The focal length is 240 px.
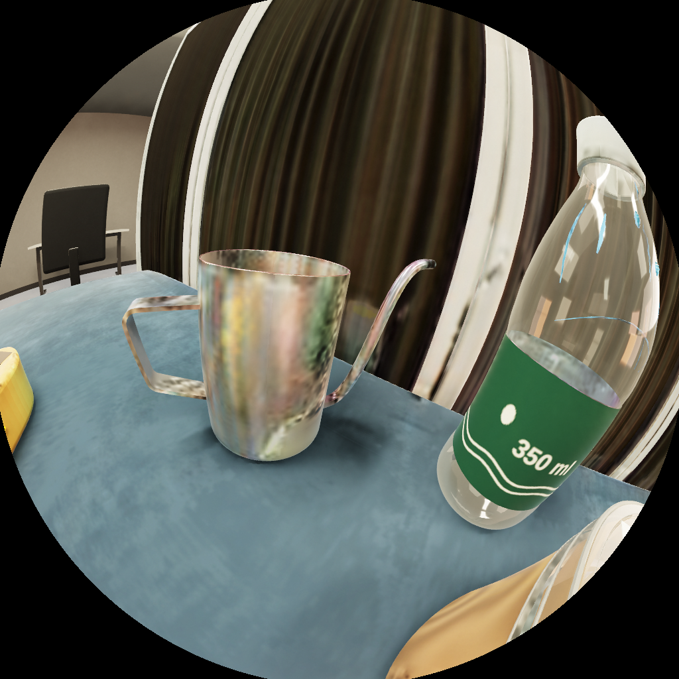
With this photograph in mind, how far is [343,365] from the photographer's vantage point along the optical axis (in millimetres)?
160

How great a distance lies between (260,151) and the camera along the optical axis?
26.6 centimetres

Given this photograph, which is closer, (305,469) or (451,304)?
(305,469)

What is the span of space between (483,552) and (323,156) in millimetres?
351

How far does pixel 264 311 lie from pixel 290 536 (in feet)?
0.25

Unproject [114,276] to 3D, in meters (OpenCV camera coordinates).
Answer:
(-0.395, -0.110, 0.277)

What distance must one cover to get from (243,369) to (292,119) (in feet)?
1.14

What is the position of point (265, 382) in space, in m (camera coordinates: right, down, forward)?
(-0.023, 0.013, 0.071)

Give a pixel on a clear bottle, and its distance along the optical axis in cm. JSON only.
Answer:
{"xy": [587, 361], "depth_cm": 3.9}

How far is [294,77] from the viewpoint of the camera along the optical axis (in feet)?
0.64

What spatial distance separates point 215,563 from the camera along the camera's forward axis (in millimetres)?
45

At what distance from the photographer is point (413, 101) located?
5.89 inches

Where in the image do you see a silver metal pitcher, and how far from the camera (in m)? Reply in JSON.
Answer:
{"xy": [253, 333], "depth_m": 0.064}

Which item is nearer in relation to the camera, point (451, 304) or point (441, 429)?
point (441, 429)

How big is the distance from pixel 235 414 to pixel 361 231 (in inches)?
8.39

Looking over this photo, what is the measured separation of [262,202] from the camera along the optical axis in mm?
290

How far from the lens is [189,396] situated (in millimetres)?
83

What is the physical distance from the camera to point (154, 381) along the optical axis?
0.240 ft
